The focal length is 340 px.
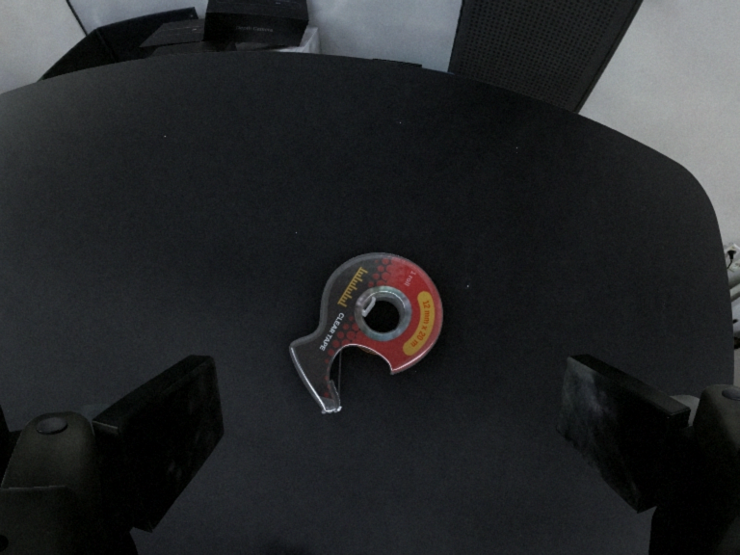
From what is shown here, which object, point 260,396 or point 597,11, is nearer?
point 260,396

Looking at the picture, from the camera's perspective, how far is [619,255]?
20.9cm

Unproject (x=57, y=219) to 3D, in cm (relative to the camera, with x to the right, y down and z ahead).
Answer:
(-29.2, -5.4, 22.1)

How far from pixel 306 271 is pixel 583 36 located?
681 mm

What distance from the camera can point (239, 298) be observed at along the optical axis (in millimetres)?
198

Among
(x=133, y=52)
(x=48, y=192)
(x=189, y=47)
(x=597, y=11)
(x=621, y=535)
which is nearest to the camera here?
(x=621, y=535)

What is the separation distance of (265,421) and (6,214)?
39.6cm

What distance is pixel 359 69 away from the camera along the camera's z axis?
0.269 meters

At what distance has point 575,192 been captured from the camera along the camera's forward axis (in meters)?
0.226

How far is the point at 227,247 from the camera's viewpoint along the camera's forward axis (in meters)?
0.210

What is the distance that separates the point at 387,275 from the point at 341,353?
5.1 cm

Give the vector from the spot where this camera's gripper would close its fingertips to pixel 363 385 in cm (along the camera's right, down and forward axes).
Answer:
(-1.0, 3.1, 9.4)

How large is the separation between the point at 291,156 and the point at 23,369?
0.295m

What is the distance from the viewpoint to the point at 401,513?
157mm

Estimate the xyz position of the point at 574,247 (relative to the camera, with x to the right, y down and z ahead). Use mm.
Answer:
(144, -21, 211)

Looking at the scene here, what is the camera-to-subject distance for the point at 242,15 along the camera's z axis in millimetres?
471

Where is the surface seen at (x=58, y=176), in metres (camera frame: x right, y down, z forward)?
(-0.324, -0.105, 0.239)

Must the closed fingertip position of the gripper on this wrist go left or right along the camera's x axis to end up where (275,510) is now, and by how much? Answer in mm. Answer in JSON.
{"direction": "left", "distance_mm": 60}

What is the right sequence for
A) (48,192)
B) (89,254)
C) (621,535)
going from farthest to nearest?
(48,192), (89,254), (621,535)

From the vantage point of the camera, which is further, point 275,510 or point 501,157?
point 501,157

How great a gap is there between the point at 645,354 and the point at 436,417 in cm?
16.1

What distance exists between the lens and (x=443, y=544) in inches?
5.88

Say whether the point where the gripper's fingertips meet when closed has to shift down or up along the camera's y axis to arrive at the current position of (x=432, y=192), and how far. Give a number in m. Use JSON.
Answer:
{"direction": "up", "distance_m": 0.086}

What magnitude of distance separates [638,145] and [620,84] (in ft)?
1.464

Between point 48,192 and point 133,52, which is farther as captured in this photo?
point 133,52

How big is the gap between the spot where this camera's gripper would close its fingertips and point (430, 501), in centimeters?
12.2

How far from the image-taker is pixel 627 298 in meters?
0.198
